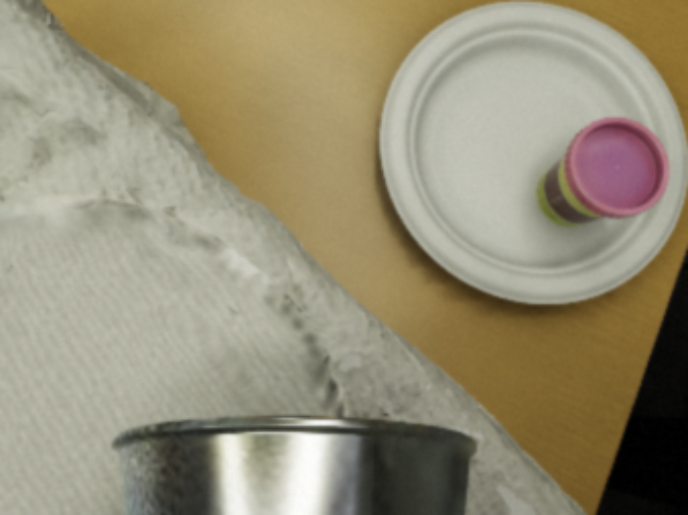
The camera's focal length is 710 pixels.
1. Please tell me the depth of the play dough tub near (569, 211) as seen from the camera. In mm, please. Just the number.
386
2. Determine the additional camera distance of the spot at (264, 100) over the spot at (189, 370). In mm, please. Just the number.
183
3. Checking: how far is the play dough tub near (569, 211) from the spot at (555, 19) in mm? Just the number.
115
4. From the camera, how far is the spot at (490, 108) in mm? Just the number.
419
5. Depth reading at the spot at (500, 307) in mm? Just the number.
400
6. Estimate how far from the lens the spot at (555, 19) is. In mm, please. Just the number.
416
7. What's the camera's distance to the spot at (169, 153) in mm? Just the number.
221
